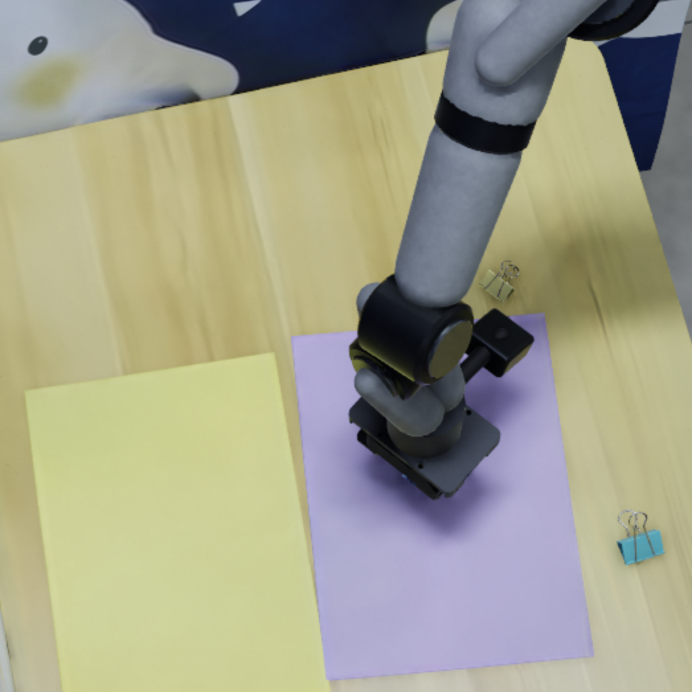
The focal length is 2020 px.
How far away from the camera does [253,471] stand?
1643 millimetres

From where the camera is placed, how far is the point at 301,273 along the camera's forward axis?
1.717m

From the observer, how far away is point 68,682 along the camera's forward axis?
1572 mm

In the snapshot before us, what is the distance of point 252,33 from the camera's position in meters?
1.694

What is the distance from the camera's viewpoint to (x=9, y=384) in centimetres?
167.5

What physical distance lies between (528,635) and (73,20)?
2.018ft

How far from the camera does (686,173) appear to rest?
2592 millimetres

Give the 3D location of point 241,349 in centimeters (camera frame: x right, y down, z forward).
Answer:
(-8.7, 0.3, 168.8)

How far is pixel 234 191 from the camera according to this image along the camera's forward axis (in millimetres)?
1747

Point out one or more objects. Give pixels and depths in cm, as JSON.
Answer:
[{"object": "yellow paper sheet", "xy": [168, 533], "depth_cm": 162.2}]

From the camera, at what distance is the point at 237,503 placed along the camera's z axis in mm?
1632

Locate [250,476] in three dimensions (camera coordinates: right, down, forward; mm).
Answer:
(-78, 107, 1642)
